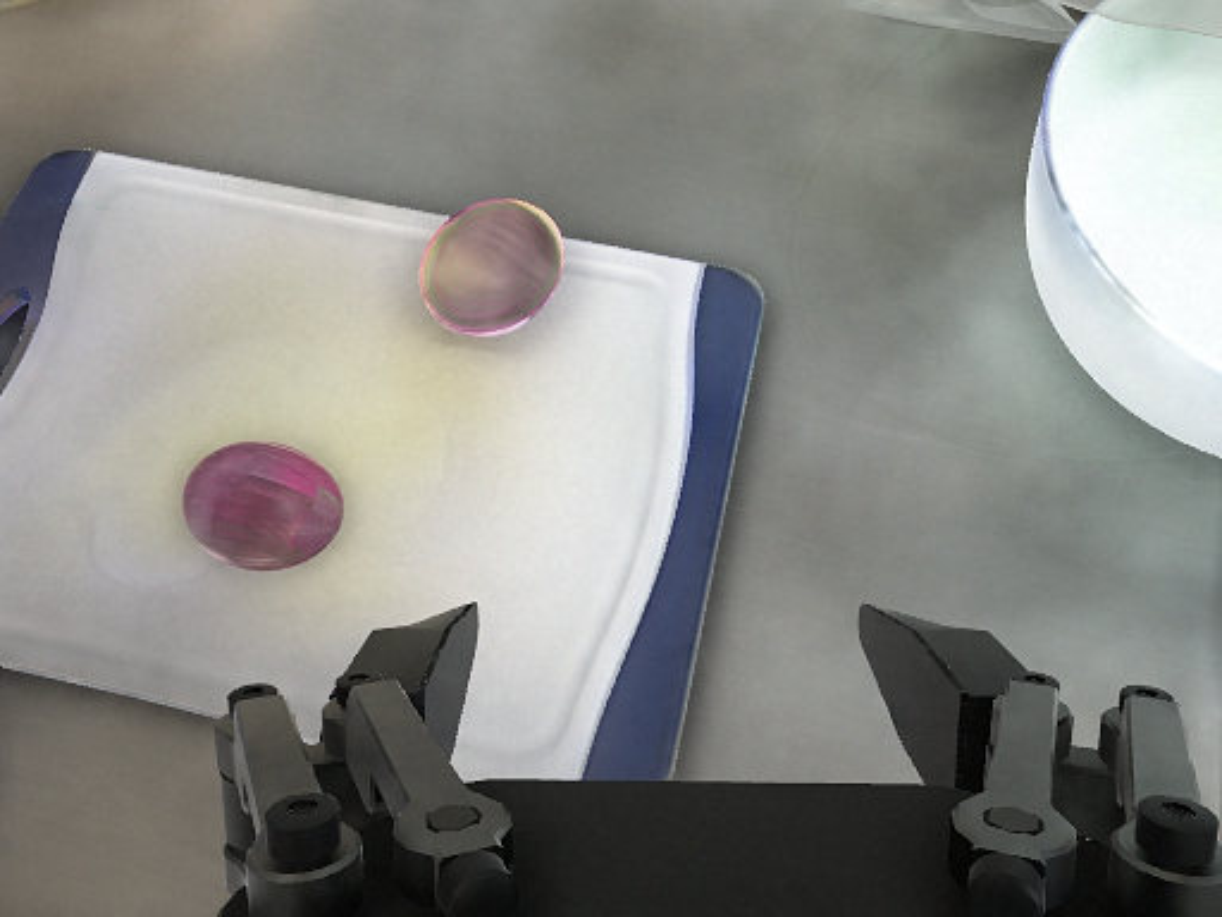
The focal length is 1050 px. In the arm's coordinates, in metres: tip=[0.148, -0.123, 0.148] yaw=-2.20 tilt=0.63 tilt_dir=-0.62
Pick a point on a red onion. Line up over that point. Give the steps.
Red onion: at (275, 519)
Where the gripper would land: (650, 731)
Gap right in the picture ≈ -0.118 m
Gap up in the picture ≈ 0.062 m
Picture right, in the arm's axes = (cos(yaw), sin(yaw)) = (cos(-2.20), sin(-2.20)) = (-0.589, -0.808)
Picture up, in the arm's axes = (-sin(yaw), cos(yaw)) = (0.808, -0.589)
Move = gap right * picture right + gap up * picture up = -0.118 * (-0.589, -0.808) + 0.062 * (0.808, -0.589) = (0.120, 0.059) m
Target = tip + move = (0.148, -0.123) + (0.120, 0.059) = (0.268, -0.064) m
Distance to move = sqrt(0.120^2 + 0.059^2) = 0.134 m
Lined up already (within 0.02 m)? 0.134 >= 0.02, so no
